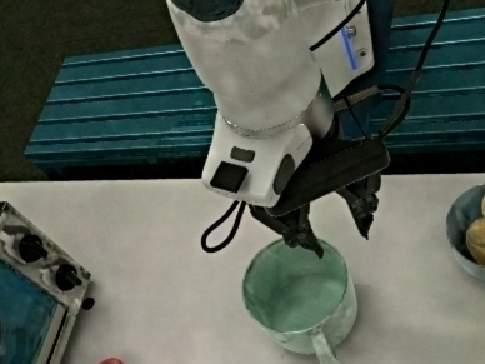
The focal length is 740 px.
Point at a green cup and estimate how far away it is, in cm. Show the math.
Position in the image: (290, 308)
Endpoints: (250, 262), (354, 321)
Apparent size = √((354 − 250)² + (321 − 262)²) = 120 px
Physical size ≈ 13.7 cm
Depth = focal length × physical size ÷ apparent size = 740 × 13.7 ÷ 120 = 84.5 cm
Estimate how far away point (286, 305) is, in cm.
91.0
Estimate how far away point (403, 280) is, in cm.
87.5
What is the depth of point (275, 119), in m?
0.559
